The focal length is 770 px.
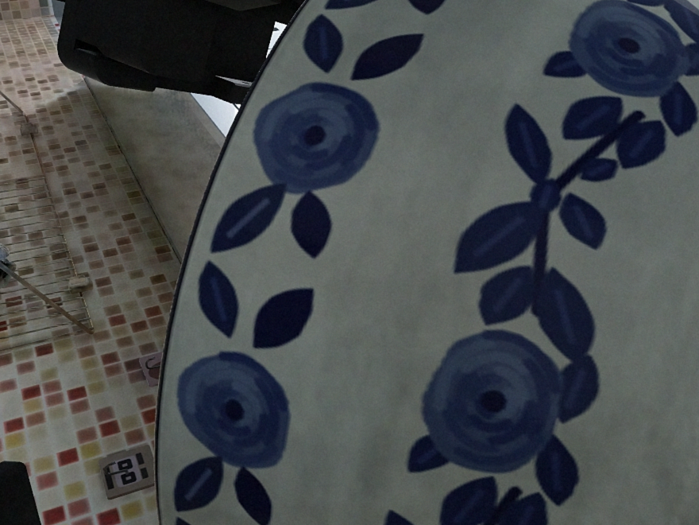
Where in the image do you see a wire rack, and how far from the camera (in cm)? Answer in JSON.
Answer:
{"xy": [86, 285], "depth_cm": 110.9}

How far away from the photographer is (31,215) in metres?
1.26

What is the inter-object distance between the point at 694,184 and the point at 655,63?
0.02 metres

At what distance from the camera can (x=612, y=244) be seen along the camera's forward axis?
8.4 cm

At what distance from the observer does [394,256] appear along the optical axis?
86 millimetres

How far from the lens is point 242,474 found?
0.314 feet

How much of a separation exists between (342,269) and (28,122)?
166.6cm

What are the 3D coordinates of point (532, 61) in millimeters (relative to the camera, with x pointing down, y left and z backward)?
(-24, -22, -91)

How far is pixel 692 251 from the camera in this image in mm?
84

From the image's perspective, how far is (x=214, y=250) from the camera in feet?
0.31

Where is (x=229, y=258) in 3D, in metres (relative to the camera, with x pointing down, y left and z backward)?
(-0.001, 0.015, -0.094)

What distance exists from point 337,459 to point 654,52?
6.2 centimetres

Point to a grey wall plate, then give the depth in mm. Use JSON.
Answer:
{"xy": [128, 468], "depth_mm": 845}

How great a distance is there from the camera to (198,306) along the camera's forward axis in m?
0.10

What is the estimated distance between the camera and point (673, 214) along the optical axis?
0.279ft
